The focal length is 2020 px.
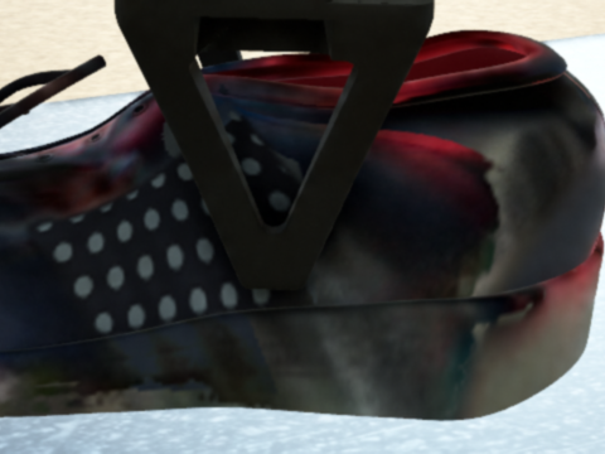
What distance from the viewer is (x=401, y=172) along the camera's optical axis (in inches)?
18.57

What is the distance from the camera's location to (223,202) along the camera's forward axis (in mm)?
455

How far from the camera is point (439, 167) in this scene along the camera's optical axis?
47.2 cm

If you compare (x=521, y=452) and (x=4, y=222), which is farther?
(x=521, y=452)

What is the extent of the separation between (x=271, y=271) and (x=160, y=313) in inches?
1.11

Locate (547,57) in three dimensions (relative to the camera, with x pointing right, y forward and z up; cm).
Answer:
(5.8, 47.7, 4.0)

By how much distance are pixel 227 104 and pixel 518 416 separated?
1.390 m

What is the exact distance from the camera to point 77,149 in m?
0.498

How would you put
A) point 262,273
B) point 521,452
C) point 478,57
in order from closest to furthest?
1. point 262,273
2. point 478,57
3. point 521,452

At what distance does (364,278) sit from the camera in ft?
1.535

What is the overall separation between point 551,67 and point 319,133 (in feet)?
0.186

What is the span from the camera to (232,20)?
0.433 meters

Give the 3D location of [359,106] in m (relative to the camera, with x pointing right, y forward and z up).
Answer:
(0.012, 0.438, 0.026)

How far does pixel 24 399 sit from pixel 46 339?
0.014 m

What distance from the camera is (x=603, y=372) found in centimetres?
193.8

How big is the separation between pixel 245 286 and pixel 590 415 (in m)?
1.414

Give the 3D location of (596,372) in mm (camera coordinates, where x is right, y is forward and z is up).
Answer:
(283, 1938, -140)

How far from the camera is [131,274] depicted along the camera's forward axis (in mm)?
471

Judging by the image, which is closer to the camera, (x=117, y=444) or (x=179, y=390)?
(x=179, y=390)

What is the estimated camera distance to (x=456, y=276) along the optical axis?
1.538ft

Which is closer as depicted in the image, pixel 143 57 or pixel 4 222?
pixel 143 57

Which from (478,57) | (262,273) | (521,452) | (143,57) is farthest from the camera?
(521,452)
